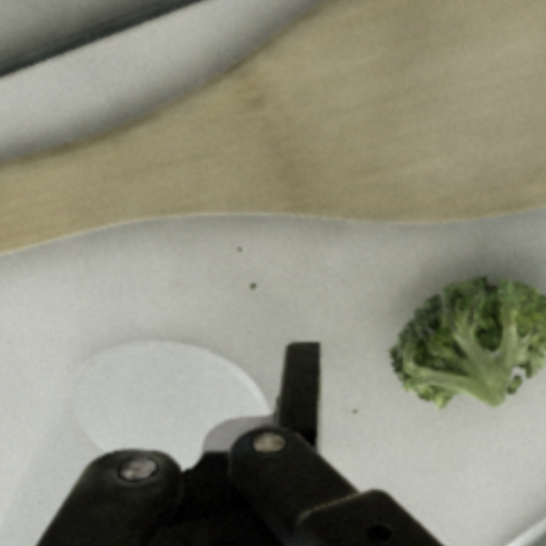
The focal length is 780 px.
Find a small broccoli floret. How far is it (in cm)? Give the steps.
Position in the image: (508, 329)
Edge pixels: (416, 396), (534, 287)
Apparent span = √((534 − 416)² + (396 − 287)²) = 161 px
Real span ≈ 3.8 cm
Depth = focal length × real span ÷ apparent span = 780 × 3.8 ÷ 161 = 18.4 cm
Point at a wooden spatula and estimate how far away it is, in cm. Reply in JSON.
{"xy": [390, 121], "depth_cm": 16.3}
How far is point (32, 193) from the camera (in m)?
0.17
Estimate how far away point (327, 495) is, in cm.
10.5
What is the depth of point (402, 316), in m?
0.20
